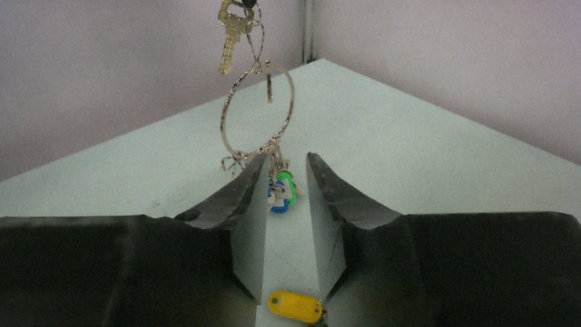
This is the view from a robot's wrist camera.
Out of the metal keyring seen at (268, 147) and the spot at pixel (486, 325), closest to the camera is the spot at pixel (486, 325).
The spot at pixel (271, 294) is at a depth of 27 centimeters.
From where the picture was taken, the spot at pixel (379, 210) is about 8 centimeters away.
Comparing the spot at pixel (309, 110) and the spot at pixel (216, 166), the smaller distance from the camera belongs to the spot at pixel (216, 166).
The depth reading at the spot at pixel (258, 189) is 11 centimeters.
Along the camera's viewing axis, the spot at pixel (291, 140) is 44 centimeters out.
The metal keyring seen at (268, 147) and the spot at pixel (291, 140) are 17 centimeters apart.
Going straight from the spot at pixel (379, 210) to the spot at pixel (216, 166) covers 35 centimeters.
